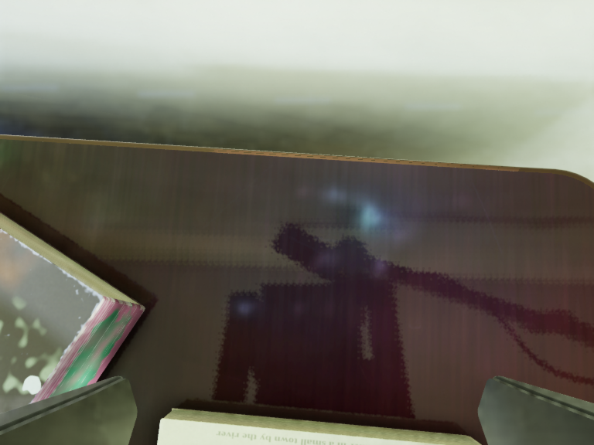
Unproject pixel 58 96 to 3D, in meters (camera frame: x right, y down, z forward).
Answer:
(-0.121, -0.064, 0.253)

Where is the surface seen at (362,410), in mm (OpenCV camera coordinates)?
(23, 66, 175)

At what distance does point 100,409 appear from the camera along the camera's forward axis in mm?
86

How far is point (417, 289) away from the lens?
0.594 ft

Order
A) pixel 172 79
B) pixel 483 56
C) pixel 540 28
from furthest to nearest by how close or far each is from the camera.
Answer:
pixel 172 79 > pixel 483 56 > pixel 540 28

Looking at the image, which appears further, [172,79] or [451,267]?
[172,79]

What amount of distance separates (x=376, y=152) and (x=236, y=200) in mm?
154

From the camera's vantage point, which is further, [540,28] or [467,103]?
[467,103]

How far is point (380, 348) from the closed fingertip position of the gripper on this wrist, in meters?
0.081

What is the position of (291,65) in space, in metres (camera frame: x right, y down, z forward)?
(-0.002, -0.065, 0.206)

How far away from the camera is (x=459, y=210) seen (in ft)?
0.607

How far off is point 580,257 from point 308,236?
9.9 cm

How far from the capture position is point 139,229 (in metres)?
0.187

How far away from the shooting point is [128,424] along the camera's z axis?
10.0 centimetres

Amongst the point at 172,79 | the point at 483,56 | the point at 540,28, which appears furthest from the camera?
the point at 172,79

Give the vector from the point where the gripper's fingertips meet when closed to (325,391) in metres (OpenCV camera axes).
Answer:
(0.008, 0.025, 0.073)

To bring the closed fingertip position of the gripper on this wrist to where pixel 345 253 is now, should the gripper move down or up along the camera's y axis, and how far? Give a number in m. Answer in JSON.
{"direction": "up", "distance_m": 0.024}

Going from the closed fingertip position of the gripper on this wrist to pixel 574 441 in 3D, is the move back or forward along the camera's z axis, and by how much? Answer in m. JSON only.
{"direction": "back", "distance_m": 0.033}

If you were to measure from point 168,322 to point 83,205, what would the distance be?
55mm

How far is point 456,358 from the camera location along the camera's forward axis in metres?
0.177

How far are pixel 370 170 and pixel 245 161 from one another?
0.156 feet

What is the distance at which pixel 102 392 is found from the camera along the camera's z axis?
0.285 ft

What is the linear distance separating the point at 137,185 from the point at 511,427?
150mm

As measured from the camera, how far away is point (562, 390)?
175mm

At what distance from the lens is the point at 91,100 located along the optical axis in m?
0.256

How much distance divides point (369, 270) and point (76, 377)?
0.350 ft

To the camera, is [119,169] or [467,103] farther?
[467,103]
